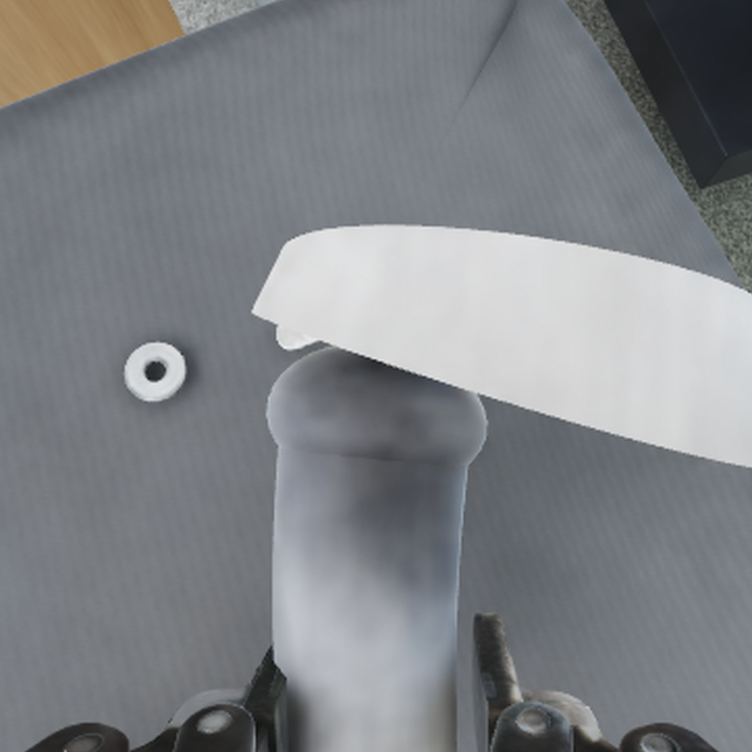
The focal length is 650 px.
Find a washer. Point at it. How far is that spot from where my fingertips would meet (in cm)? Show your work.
Where the fingertips would meet: pixel (396, 651), depth ≈ 14.8 cm
Washer: pixel (160, 352), depth ≈ 21.0 cm
Forward = object depth − fingertip depth = 21.0 − 14.8 = 6.2 cm
Right of the fingertips ≈ -8.1 cm
Down from the fingertips ≈ -7.1 cm
Total distance = √(forward² + right² + down²) = √(6.2² + (-8.1)² + (-7.1)²) = 12.4 cm
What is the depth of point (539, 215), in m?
0.236
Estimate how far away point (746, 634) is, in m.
0.214
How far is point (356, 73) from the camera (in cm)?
23.1
